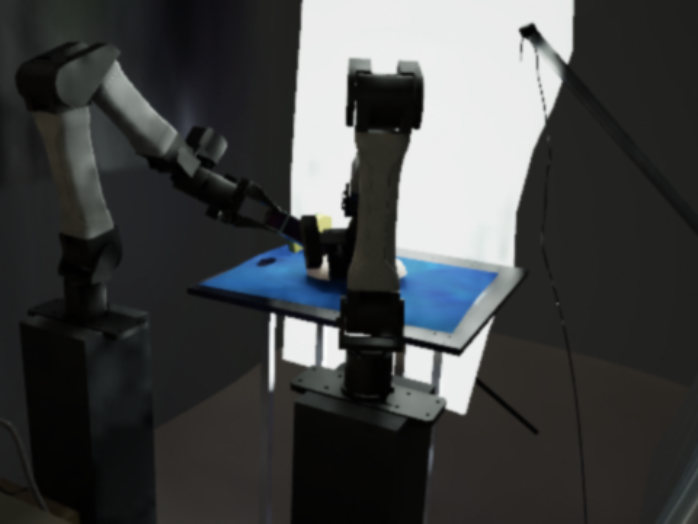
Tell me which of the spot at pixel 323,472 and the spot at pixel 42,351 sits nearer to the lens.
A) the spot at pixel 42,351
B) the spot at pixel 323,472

B)

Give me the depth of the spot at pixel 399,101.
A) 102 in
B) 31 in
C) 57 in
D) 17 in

B)

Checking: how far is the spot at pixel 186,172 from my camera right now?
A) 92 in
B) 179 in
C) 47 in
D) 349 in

C)

